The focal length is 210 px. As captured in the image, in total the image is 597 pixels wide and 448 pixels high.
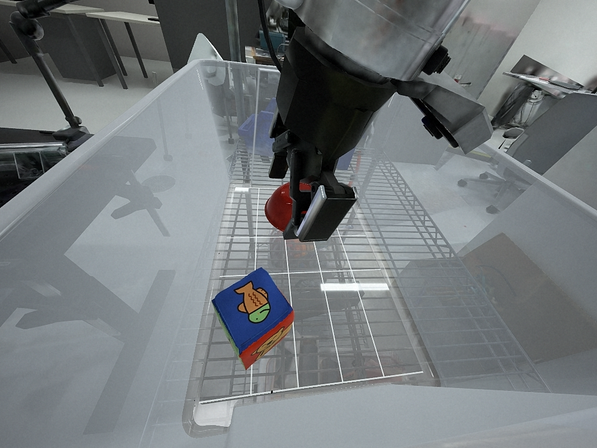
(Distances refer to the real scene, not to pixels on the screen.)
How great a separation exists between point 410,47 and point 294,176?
4.29 inches

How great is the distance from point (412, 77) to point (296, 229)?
0.460 ft

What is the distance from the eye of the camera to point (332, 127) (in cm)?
13.6

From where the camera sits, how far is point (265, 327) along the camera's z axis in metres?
0.23

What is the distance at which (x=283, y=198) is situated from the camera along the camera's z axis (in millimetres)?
436

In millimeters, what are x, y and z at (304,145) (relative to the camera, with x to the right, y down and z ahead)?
(5, -67, 173)

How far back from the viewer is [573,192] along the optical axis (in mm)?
703

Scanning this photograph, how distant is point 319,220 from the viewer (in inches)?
6.36

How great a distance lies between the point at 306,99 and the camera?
12.9 cm

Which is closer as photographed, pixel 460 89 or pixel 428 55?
pixel 428 55

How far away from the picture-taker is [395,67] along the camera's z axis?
0.10 m

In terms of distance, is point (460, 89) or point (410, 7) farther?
point (460, 89)

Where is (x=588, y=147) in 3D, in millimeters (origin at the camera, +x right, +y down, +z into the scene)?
(987, -263, 675)

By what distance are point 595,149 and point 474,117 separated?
1.04m

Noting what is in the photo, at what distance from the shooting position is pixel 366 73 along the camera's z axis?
0.11 meters

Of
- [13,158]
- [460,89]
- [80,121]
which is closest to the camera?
[460,89]

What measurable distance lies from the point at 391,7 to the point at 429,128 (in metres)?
0.09
